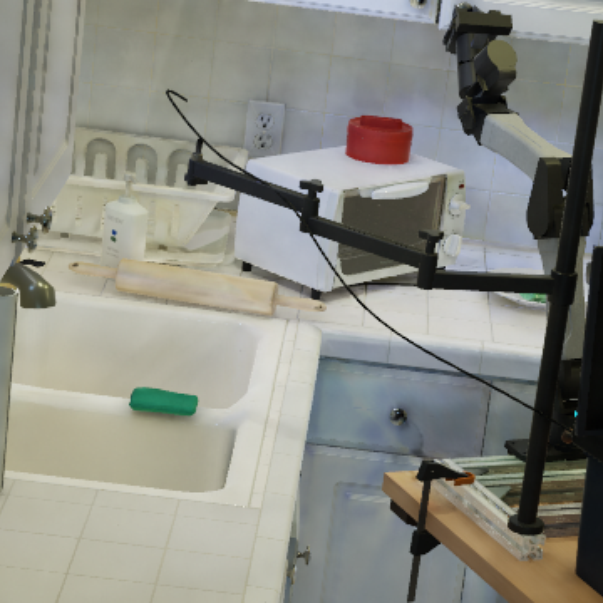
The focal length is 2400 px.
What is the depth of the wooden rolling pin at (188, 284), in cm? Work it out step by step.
Physical size ≈ 44.8 cm
Opposite edges: (68, 265), (326, 307)
Size in the image = √((326 − 68)² + (307 − 265)²) = 261 px
Distance from the camera = focal length × physical size / size in the image = 2400 × 44.8 / 261 = 412.0 cm
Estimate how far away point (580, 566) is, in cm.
347.0
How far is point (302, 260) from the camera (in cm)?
417.6
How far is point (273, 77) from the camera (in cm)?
454.9
